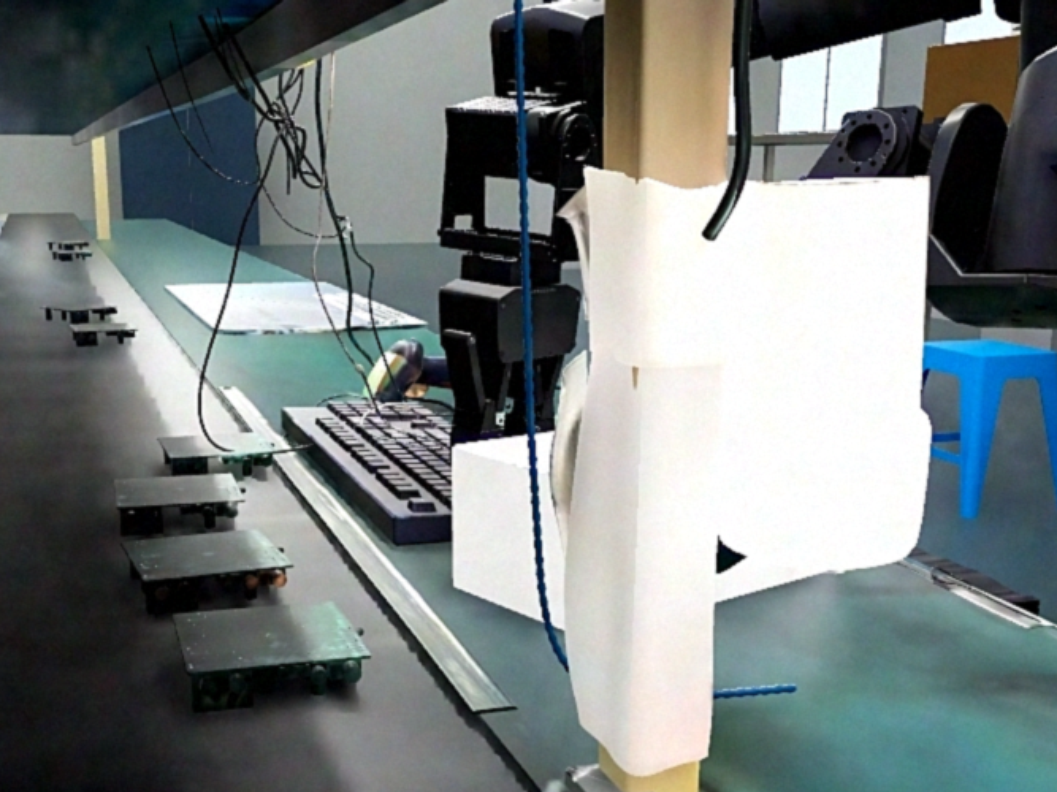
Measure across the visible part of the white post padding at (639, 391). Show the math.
Actual span ≈ 22.6 cm
Edges: (613, 759), (654, 180)
Apparent span = √((654 - 613)² + (759 - 180)²) = 580 px
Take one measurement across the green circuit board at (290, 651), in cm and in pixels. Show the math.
Actual span ≈ 9.1 cm
Edges: (183, 663), (365, 644)
Apparent span = √((365 - 183)² + (663 - 644)²) = 183 px
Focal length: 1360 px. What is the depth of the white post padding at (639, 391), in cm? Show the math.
Distance = focal length × actual span / apparent span = 1360 × 22.6 / 580 = 53.0 cm
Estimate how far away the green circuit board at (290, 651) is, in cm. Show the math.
Distance = focal length × actual span / apparent span = 1360 × 9.1 / 183 = 67.6 cm
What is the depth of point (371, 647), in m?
0.758
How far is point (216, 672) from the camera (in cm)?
65.9
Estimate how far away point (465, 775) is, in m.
0.599
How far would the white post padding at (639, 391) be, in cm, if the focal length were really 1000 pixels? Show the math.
Distance = focal length × actual span / apparent span = 1000 × 22.6 / 580 = 39.0 cm
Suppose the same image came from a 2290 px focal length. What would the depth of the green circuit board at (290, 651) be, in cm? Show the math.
Distance = focal length × actual span / apparent span = 2290 × 9.1 / 183 = 113.9 cm
